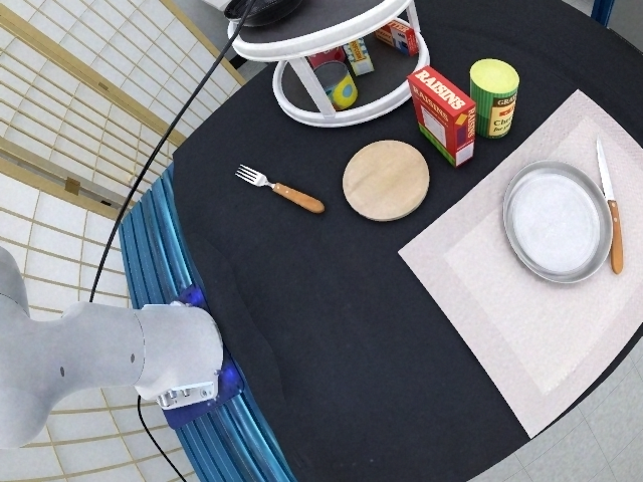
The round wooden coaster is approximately 12 centimeters in width.
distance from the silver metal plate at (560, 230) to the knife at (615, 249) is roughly 9 centimeters
